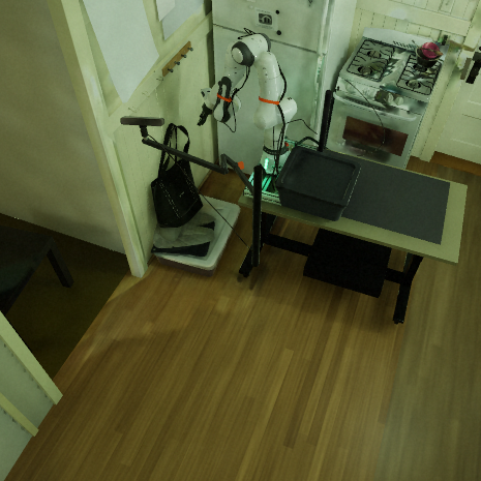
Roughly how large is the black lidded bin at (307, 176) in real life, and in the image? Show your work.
True size ≈ 38.7 cm
Opposite edges: (283, 165), (353, 186)
Size in pixels = √((353 − 283)² + (186 − 165)²) = 73 px
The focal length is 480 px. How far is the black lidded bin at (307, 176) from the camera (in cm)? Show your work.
Depth = focal length × true size ÷ size in pixels = 480 × 38.7 ÷ 73 = 254.5 cm
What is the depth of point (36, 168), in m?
2.757
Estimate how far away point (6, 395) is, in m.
2.130
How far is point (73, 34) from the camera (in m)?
1.820
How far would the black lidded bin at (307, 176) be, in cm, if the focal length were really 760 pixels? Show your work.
Depth = focal length × true size ÷ size in pixels = 760 × 38.7 ÷ 73 = 402.9 cm
